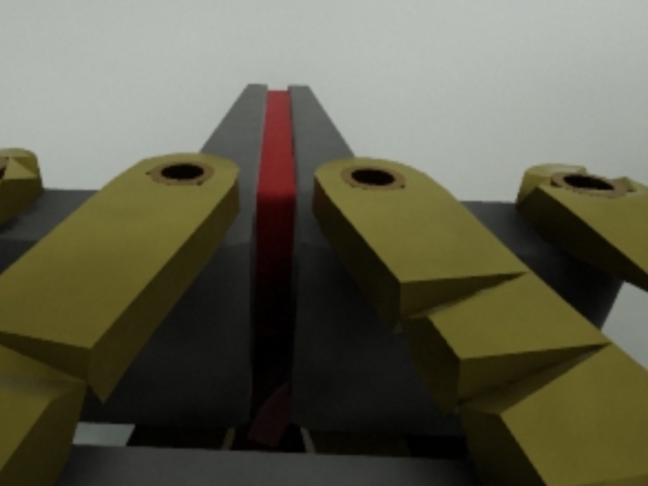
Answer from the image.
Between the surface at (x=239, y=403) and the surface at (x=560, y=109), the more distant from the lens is the surface at (x=560, y=109).
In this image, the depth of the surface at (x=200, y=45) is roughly 0.13 m.
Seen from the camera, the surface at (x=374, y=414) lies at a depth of 0.05 m.
